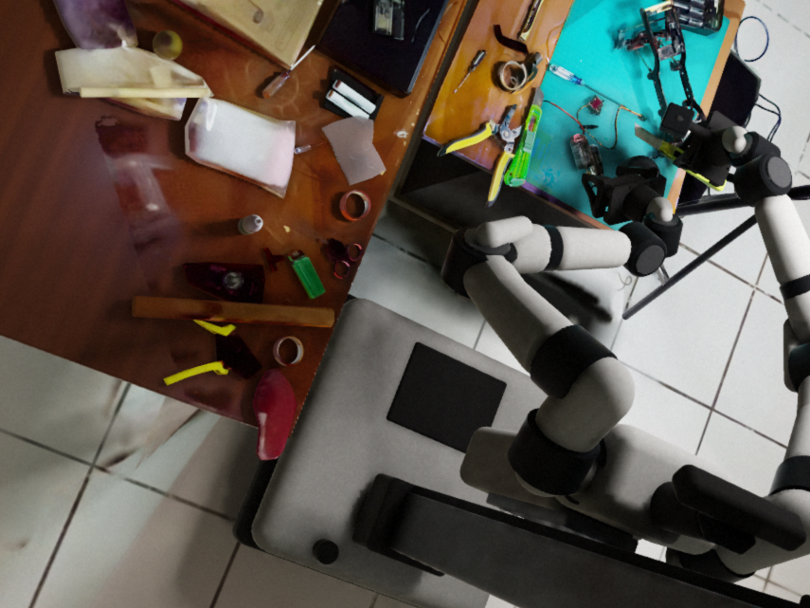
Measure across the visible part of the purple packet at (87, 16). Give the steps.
True span ≈ 9.2 cm
Endpoints: (63, 26), (125, 2)
Span in the image = √((125 − 63)² + (26 − 2)²) = 66 px
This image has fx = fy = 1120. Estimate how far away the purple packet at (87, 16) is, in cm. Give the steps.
Depth = focal length × true span / span in the image = 1120 × 9.2 / 66 = 156.1 cm
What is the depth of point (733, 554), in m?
1.406
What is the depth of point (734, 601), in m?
1.131
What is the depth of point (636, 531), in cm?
138.4
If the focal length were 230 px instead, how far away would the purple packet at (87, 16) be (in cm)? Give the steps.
Depth = focal length × true span / span in the image = 230 × 9.2 / 66 = 32.1 cm
